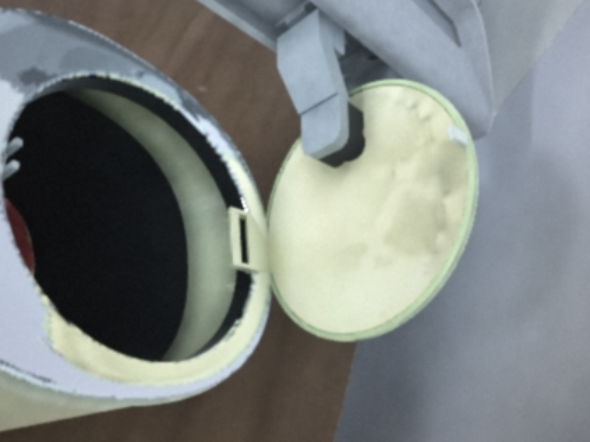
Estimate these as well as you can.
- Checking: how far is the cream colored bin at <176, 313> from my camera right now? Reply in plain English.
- 196 millimeters.
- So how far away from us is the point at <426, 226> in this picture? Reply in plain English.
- Around 150 millimeters.
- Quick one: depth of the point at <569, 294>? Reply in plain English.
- Roughly 205 millimeters.
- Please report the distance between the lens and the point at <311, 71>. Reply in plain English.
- Roughly 177 millimeters.
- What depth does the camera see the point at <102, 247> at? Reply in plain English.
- I'd estimate 220 millimeters.
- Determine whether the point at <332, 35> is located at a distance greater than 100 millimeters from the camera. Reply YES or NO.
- YES
